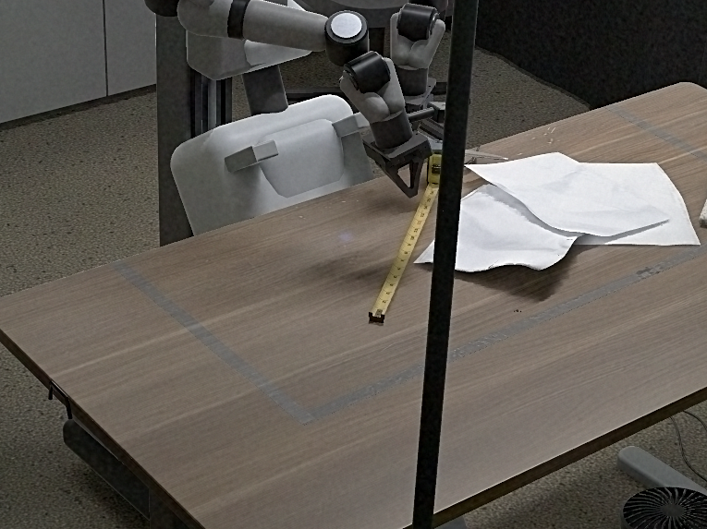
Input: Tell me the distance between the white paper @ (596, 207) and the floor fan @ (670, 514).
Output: 0.84 m
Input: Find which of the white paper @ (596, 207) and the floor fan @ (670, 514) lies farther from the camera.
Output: the floor fan
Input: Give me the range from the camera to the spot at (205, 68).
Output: 2.85 m
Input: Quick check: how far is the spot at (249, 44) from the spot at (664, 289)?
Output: 0.86 m
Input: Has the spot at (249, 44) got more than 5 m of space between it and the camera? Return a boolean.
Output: false
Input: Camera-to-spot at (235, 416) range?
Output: 2.14 m
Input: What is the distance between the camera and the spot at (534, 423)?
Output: 2.16 m
